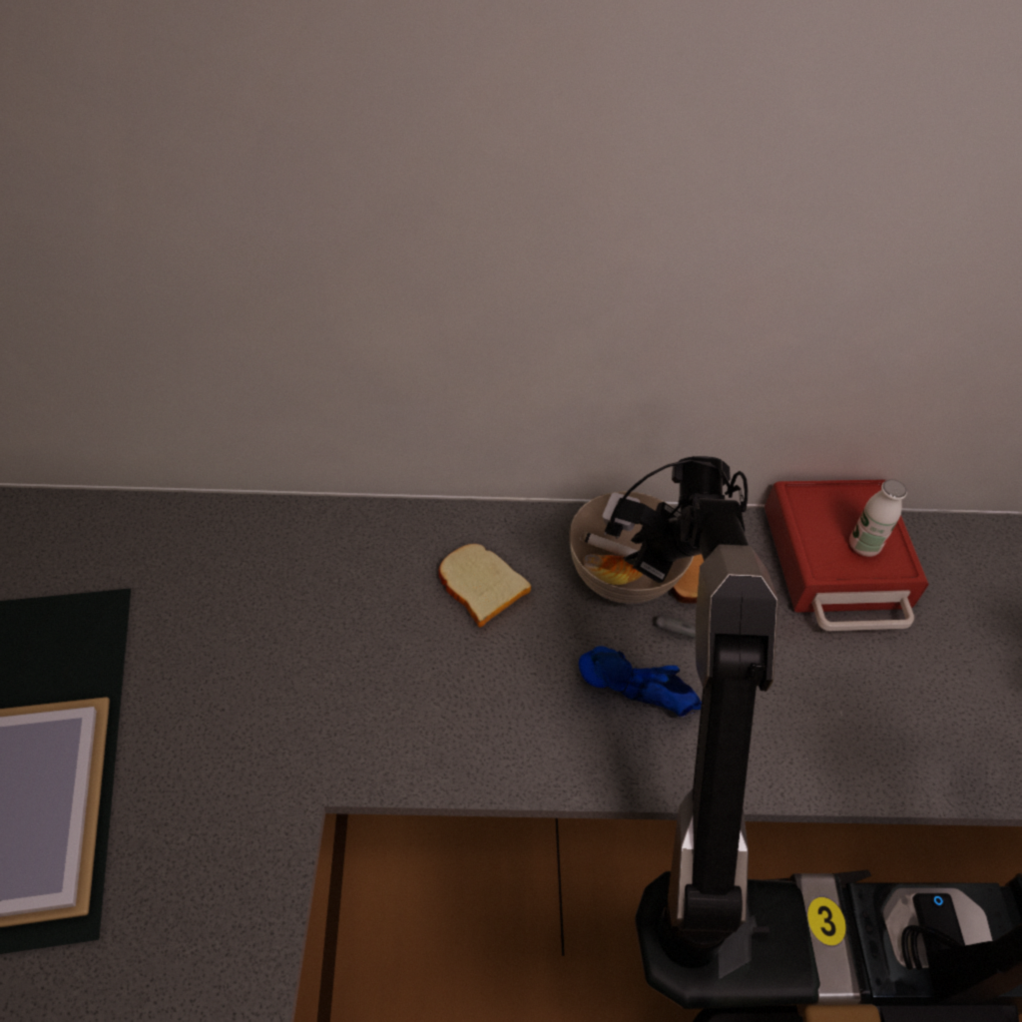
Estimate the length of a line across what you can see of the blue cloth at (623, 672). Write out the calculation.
Physical size: about 17.9 cm
Endpoints: (580, 657), (699, 698)
Size in pixels = sqrt((699 - 580)^2 + (698 - 657)^2) = 126 px
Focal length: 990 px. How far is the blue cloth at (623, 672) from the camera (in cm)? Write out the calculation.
Distance = focal length * physical size / size in pixels = 990 * 17.9 / 126 = 140.6 cm
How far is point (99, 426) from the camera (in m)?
1.536
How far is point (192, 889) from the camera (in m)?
1.250
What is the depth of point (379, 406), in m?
1.509
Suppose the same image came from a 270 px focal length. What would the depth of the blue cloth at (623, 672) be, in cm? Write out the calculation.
Distance = focal length * physical size / size in pixels = 270 * 17.9 / 126 = 38.4 cm
